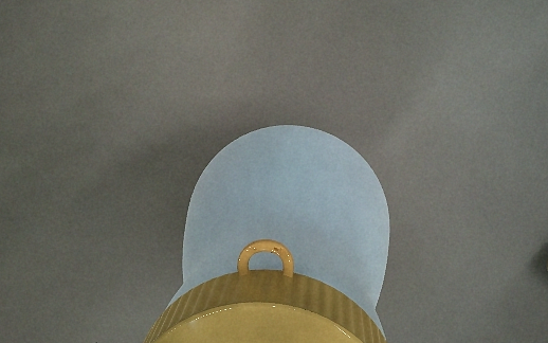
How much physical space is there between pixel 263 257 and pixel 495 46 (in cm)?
19.4

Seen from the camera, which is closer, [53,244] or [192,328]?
[192,328]

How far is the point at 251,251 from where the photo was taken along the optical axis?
14.9 cm

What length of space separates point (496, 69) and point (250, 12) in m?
0.10

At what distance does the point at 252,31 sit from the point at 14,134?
4.41 inches

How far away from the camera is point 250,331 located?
0.13 m

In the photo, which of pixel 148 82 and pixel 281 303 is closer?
pixel 281 303

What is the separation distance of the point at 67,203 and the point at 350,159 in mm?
147

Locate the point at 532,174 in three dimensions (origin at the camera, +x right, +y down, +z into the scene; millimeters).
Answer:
(107, 1, 331)

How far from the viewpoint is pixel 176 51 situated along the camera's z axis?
1.087 ft

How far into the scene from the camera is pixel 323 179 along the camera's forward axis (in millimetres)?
229

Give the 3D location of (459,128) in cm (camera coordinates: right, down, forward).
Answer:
(7.6, -1.8, 32.9)

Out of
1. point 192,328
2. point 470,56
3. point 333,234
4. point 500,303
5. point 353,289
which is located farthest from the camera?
point 500,303

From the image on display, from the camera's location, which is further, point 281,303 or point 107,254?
point 107,254

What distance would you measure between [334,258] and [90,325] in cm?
21.5

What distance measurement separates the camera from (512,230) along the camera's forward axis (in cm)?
33.7

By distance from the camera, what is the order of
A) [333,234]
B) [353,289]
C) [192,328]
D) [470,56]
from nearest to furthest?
[192,328]
[353,289]
[333,234]
[470,56]

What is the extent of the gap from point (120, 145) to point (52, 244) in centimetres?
5.5

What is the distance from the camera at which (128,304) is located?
360 mm

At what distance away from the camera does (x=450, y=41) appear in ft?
1.05

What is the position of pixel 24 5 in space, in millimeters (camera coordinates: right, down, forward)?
(-103, -68, 332)

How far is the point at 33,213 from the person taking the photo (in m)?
0.35

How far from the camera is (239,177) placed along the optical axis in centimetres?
23.3
